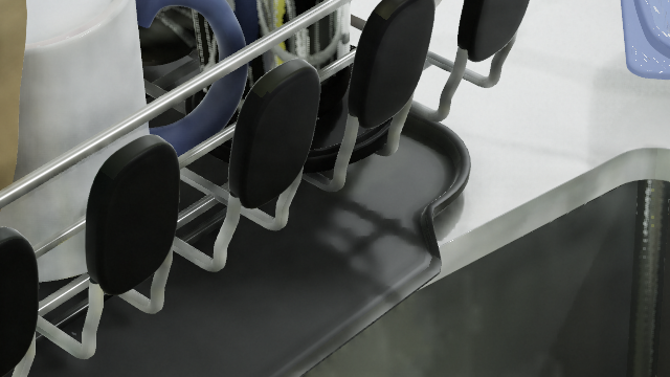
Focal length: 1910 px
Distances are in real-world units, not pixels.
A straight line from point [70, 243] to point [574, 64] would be 11.9 inches long.
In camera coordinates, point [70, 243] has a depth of 26.0 inches.
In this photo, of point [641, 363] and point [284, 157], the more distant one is point [641, 363].
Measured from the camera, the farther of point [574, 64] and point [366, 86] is point [574, 64].
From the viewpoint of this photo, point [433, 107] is 33.5 inches away.
